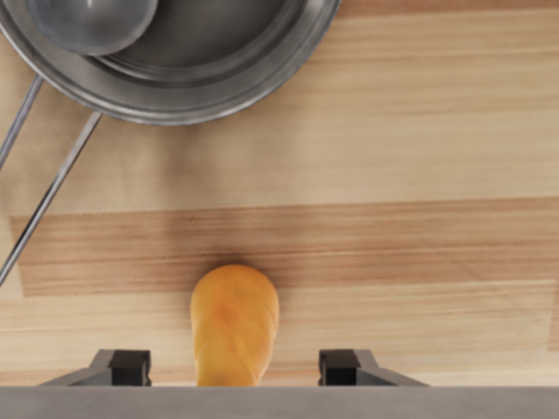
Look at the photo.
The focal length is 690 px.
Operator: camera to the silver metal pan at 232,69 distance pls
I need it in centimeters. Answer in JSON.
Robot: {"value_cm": 20.9}
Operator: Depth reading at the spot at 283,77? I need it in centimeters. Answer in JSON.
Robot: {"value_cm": 18.6}
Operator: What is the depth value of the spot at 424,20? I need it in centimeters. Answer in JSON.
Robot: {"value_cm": 21.0}
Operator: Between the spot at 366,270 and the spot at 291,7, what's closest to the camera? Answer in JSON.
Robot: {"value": "spot at 291,7"}
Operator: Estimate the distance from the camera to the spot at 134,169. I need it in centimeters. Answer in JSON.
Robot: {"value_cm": 22.3}
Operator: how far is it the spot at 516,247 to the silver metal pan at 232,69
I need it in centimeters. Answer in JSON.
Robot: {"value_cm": 11.4}
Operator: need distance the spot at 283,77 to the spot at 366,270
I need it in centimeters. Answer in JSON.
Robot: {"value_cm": 8.4}
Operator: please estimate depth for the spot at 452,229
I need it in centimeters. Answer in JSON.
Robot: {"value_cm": 23.6}
